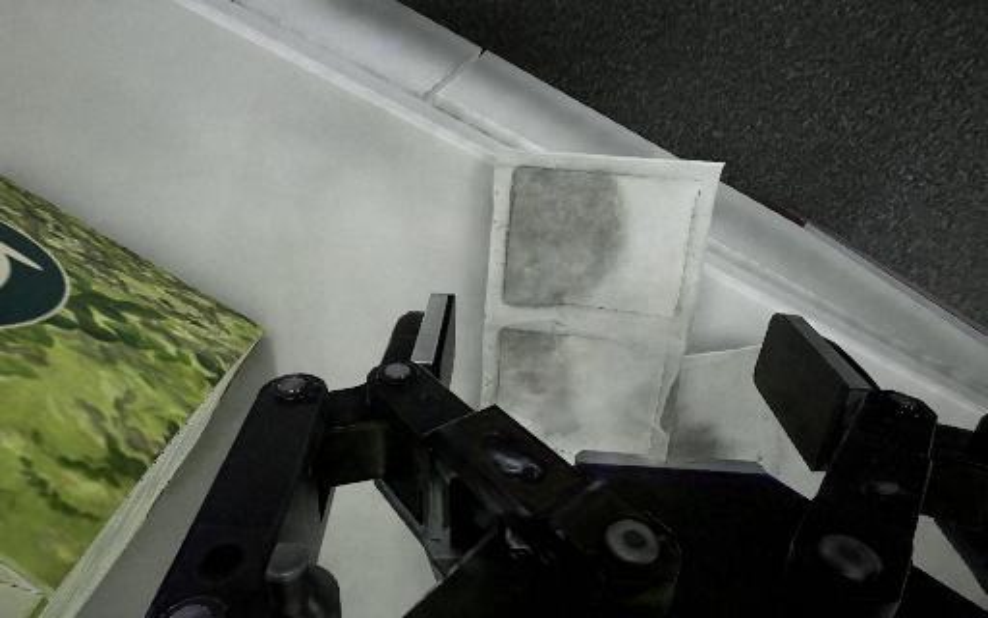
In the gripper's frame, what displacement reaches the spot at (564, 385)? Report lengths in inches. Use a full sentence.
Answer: Go 0.1 in to the left, 2.1 in down and 1.8 in forward.
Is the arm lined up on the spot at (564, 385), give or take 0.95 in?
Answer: No.
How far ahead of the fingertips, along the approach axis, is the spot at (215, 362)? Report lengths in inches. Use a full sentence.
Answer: To be level with the spot at (215, 362), the gripper must still advance 0.7 in.
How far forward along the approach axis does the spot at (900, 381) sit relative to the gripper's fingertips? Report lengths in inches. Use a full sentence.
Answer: Along the gripper's pointing direction, the spot at (900, 381) lies ahead of the fingertips by 2.2 in.
